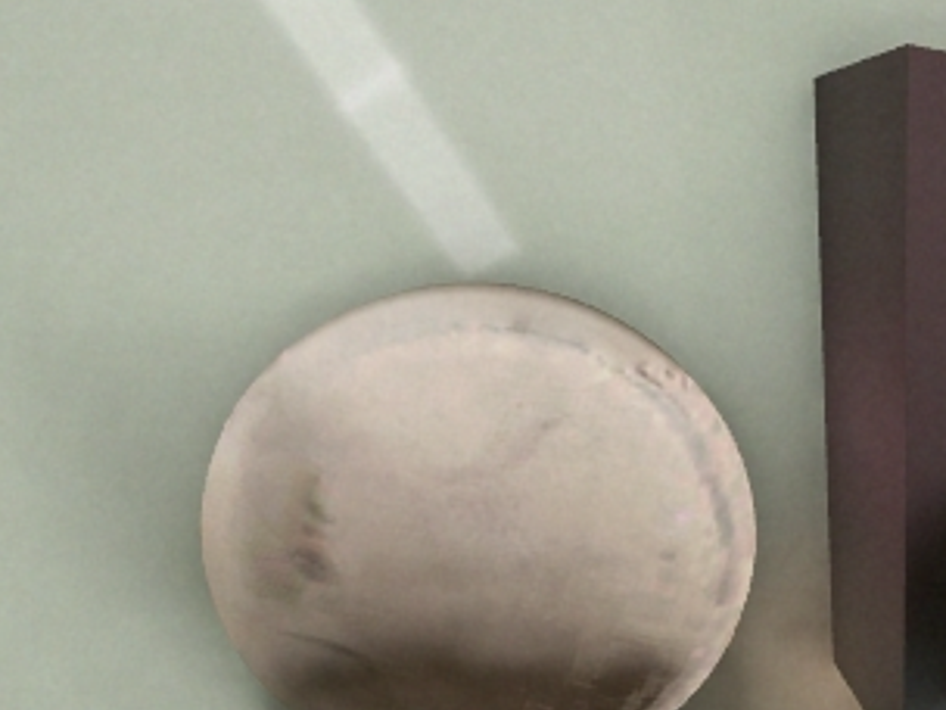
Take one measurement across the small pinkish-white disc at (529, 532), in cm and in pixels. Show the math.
True size ≈ 11.0 cm
Endpoints: (203, 532), (756, 532)
Size in pixels = 756 - 203 = 553 px
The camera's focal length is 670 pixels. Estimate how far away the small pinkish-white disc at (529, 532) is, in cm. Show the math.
Distance from the camera = focal length × true size / size in pixels = 670 × 11.0 / 553 = 13.3 cm
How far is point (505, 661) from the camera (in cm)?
13.9
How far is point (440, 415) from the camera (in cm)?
12.2
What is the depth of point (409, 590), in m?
0.134
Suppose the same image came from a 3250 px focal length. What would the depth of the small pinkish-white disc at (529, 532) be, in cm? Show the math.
Distance from the camera = focal length × true size / size in pixels = 3250 × 11.0 / 553 = 64.6 cm
